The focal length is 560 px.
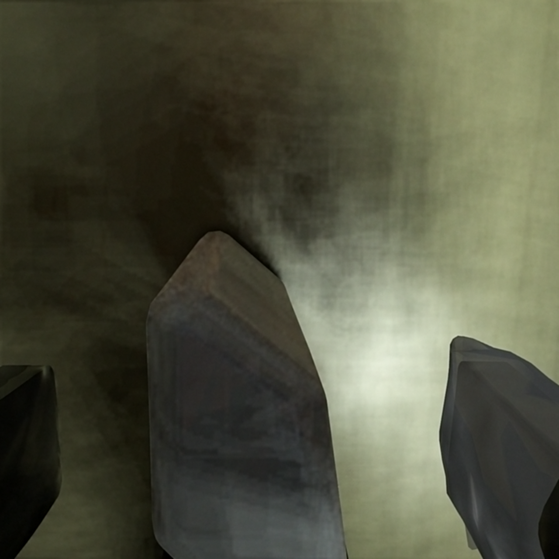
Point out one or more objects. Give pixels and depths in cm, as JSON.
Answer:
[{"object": "grey faceted block", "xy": [226, 411], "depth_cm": 7.0}]

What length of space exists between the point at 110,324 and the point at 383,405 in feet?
0.261

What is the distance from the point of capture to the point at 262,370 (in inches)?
2.74

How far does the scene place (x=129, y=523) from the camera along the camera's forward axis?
163 millimetres

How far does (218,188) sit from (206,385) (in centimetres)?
8.5

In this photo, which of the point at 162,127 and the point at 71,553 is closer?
the point at 162,127

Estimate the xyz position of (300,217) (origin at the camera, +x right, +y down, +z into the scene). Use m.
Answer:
(0.005, -0.016, 0.148)

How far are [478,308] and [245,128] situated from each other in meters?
0.080

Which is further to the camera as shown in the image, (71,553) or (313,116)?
(71,553)

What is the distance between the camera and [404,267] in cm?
15.1

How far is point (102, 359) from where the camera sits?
154 millimetres

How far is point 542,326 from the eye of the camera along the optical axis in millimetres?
155

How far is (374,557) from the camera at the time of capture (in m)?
0.167

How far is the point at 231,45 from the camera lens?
0.457ft

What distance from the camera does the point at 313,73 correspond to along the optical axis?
14.1 cm

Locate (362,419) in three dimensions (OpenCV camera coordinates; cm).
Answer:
(2.4, 4.0, 15.9)

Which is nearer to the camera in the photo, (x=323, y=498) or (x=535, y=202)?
(x=323, y=498)

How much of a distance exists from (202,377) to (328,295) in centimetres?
8.6
